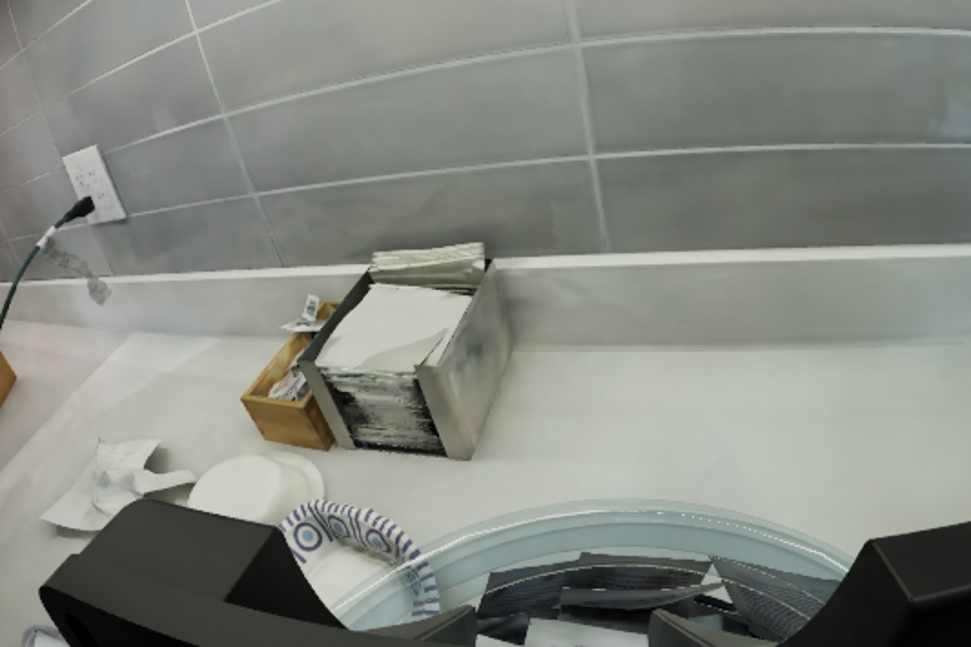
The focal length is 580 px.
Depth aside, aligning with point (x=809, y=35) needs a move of 0.190 m right and 0.196 m up.
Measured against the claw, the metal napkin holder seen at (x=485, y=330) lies left.
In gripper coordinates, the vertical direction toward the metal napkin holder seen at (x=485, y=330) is down.
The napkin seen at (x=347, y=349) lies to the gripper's left.
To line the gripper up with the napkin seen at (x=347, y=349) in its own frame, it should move 0.195 m left and 0.076 m down.
